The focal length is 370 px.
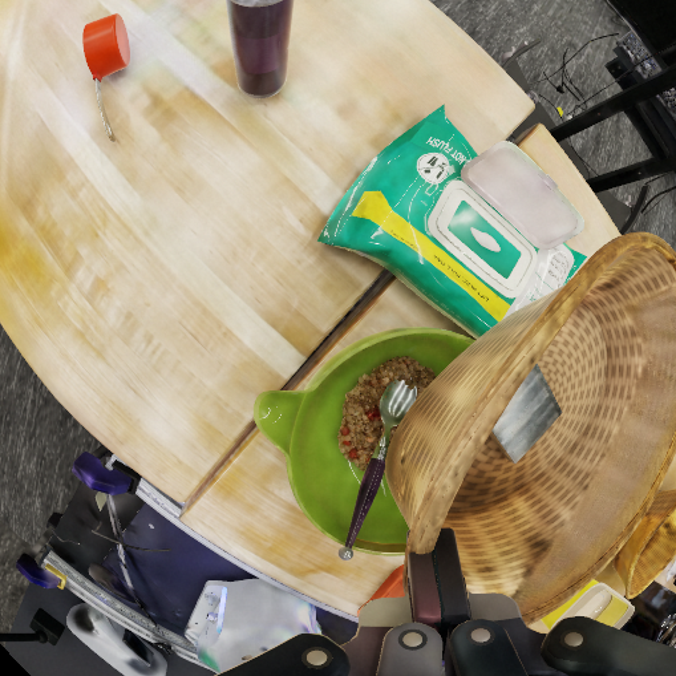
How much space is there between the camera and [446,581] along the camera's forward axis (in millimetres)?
74

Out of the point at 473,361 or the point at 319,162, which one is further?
the point at 319,162

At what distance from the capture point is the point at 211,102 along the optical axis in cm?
28.0

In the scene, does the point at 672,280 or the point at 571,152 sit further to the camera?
the point at 571,152

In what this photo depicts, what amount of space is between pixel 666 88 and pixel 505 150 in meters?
0.950

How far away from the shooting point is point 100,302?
0.289 m

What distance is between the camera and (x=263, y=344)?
316mm

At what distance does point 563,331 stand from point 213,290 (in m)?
0.271

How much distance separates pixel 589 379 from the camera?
19.8 cm

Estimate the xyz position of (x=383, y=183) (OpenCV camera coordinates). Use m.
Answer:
(0.036, -0.129, 0.287)

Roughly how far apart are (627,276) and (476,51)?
13.27 inches

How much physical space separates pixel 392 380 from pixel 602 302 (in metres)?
0.186

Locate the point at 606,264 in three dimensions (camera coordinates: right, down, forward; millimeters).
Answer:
(95, -25, 104)

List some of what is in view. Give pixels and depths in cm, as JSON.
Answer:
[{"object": "green bowl", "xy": [310, 440], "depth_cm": 30.1}, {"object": "brown wicker basket", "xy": [627, 345], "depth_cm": 18.7}, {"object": "small red pot", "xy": [100, 52], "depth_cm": 21.1}]

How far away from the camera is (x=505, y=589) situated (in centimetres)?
12.8

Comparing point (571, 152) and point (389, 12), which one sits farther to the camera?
point (571, 152)

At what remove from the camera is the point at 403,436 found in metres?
0.156

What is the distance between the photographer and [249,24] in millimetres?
175
